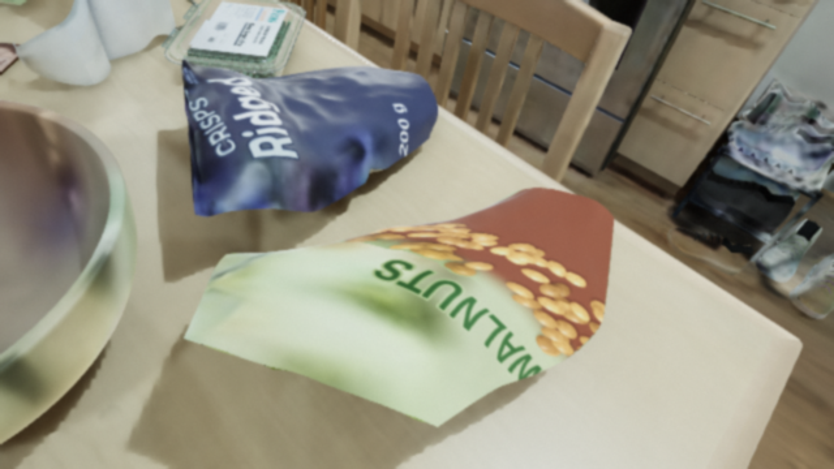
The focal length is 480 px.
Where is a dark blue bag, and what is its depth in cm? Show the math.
Location: (335, 146)
Endpoints: (189, 138), (428, 138)
Span in pixels = 428 - 189 = 239 px
True span ~ 24.6 cm
Distance from the camera = focal length * true span / span in pixels = 480 * 24.6 / 239 = 49.4 cm
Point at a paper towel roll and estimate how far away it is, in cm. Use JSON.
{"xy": [64, 56], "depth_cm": 55.1}
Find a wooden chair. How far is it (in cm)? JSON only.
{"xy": [596, 31], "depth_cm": 62.8}
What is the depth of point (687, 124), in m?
1.514
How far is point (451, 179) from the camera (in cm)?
54.3
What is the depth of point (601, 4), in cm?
141.0
